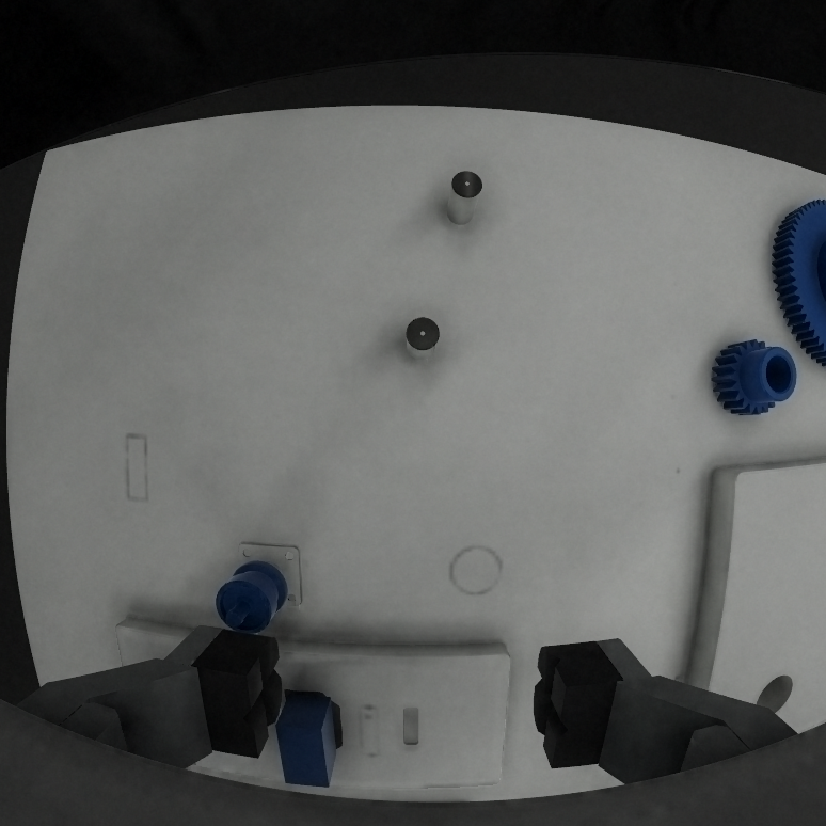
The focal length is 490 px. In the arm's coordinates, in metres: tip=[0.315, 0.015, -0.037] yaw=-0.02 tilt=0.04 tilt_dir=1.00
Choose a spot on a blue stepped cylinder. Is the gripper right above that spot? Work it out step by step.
Blue stepped cylinder: at (264, 584)
Where the gripper would land: (408, 591)
Gap right in the image ≈ -0.033 m
Gap up in the image ≈ 0.008 m
Image right, in the arm's axes = (cos(yaw), sin(yaw)) = (cos(-0.02), sin(-0.02)) = (1.000, -0.020)
Image up, in the arm's axes = (-sin(yaw), cos(yaw)) = (0.020, 1.000)
Move = gap right × image right + gap up × image up = -0.033 × (1.000, -0.020) + 0.008 × (0.020, 1.000) = (-0.033, 0.009) m
New position = tip + move = (0.315, 0.015) + (-0.033, 0.009) = (0.282, 0.024) m
Length of the move = √((-0.033)² + 0.009²) = 0.034 m
Lined up (within 0.02 m)? 0.034 ≥ 0.02, so no
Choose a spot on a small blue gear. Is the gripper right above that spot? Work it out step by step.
Small blue gear: at (750, 388)
Where the gripper would land: (408, 591)
Gap right in the image ≈ 0.096 m
Gap up in the image ≈ 0.058 m
Image right, in the arm's axes = (cos(yaw), sin(yaw)) = (cos(-0.02), sin(-0.02)) = (1.000, -0.020)
Image up, in the arm's axes = (-sin(yaw), cos(yaw)) = (0.020, 1.000)
Move = gap right × image right + gap up × image up = 0.096 × (1.000, -0.020) + 0.058 × (0.020, 1.000) = (0.097, 0.056) m
New position = tip + move = (0.315, 0.015) + (0.097, 0.056) = (0.412, 0.071) m
Length of the move = √(0.097² + 0.056²) = 0.112 m
Lined up (within 0.02 m)? 0.112 ≥ 0.02, so no
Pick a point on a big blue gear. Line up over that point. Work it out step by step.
Big blue gear: at (823, 235)
Where the gripper would land: (408, 591)
Gap right in the image ≈ 0.143 m
Gap up in the image ≈ 0.114 m
Image right, in the arm's axes = (cos(yaw), sin(yaw)) = (cos(-0.02), sin(-0.02)) = (1.000, -0.020)
Image up, in the arm's axes = (-sin(yaw), cos(yaw)) = (0.020, 1.000)
Move = gap right × image right + gap up × image up = 0.143 × (1.000, -0.020) + 0.114 × (0.020, 1.000) = (0.145, 0.111) m
New position = tip + move = (0.315, 0.015) + (0.145, 0.111) = (0.460, 0.126) m
Length of the move = √(0.145² + 0.111²) = 0.183 m
Already lined up (within 0.02 m)? 0.183 ≥ 0.02, so no
